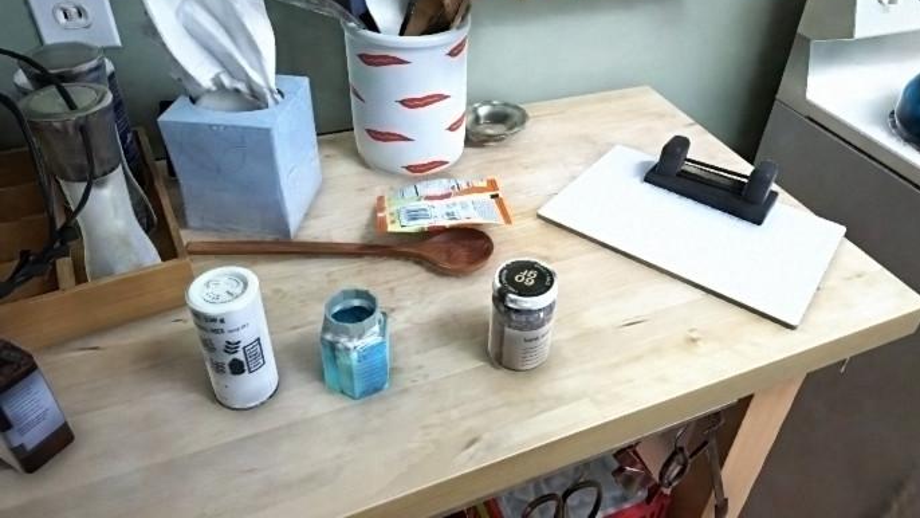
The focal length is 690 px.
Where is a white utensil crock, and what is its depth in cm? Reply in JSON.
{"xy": [396, 105], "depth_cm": 76.8}
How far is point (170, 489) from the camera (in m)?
0.493
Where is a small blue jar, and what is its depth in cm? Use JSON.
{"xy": [357, 353], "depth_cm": 53.8}
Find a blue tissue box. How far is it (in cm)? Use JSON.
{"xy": [223, 185], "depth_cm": 68.4}
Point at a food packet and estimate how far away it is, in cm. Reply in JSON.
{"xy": [440, 212], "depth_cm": 71.5}
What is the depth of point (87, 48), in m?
0.601
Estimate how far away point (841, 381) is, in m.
1.112
